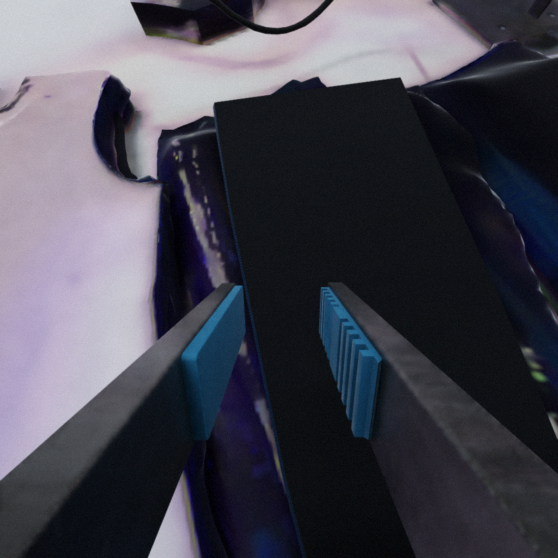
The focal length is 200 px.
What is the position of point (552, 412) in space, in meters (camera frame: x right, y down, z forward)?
(0.213, 0.104, 0.158)

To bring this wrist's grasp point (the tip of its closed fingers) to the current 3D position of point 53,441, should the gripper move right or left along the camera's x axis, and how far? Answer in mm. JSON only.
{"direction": "left", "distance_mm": 26}

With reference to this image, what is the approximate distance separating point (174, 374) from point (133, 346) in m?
0.171

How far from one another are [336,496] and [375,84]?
0.434 m

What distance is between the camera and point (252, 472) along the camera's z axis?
15.7 centimetres

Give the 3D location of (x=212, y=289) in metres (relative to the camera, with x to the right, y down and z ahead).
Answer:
(-0.067, 0.010, 0.204)

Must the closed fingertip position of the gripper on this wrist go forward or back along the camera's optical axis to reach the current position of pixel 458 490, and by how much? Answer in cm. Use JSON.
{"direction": "back", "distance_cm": 6.4}

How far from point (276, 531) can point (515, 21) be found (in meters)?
0.767

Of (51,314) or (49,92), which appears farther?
(49,92)

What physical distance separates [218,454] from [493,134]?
1.485 feet

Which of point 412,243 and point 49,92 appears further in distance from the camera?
point 49,92

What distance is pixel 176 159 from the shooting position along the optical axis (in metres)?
0.267

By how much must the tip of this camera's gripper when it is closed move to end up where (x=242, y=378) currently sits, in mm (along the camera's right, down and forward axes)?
(-33, 74, 93)

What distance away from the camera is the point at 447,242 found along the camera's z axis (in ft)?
0.639

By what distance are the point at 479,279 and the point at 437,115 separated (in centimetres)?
23.0

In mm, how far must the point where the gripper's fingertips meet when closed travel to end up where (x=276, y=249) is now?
124

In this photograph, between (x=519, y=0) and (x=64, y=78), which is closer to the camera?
(x=64, y=78)

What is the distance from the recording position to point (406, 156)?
0.751 feet

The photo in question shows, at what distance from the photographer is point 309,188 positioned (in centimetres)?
22.3

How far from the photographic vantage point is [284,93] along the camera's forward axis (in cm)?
27.1

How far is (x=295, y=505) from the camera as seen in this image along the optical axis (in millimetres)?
142

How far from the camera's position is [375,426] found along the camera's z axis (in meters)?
0.041

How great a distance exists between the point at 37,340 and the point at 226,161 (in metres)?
0.249

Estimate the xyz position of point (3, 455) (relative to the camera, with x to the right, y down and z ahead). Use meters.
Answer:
(-0.202, 0.130, 0.149)

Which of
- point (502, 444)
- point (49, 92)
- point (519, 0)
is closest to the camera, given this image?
point (502, 444)

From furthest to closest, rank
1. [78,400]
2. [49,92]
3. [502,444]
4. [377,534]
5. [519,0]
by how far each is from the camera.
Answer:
[519,0]
[49,92]
[78,400]
[377,534]
[502,444]

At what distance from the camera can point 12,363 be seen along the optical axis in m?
0.169
